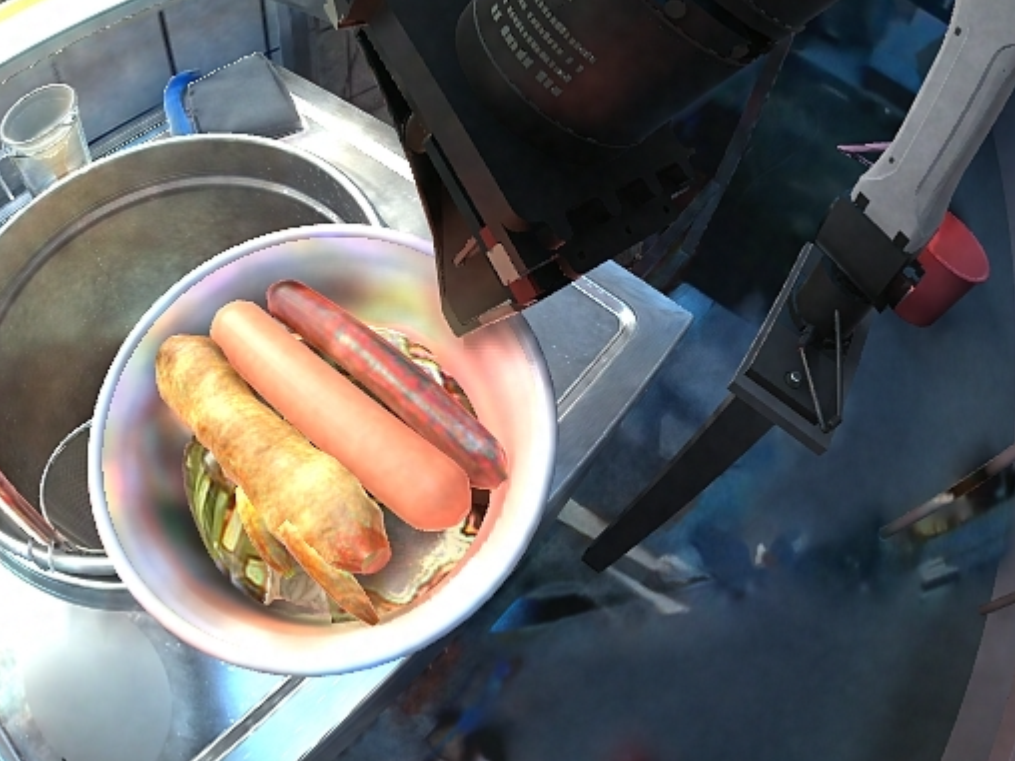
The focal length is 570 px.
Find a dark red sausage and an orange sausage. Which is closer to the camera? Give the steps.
Dark red sausage: at (418, 408), depth ≈ 18.9 cm
Orange sausage: at (424, 482), depth ≈ 16.4 cm
Compare the depths: 16.4 < 18.9
Answer: orange sausage
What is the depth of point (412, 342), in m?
0.239
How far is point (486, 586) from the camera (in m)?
0.144
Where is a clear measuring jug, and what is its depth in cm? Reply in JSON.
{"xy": [48, 126], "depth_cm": 45.0}
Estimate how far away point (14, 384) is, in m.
0.431
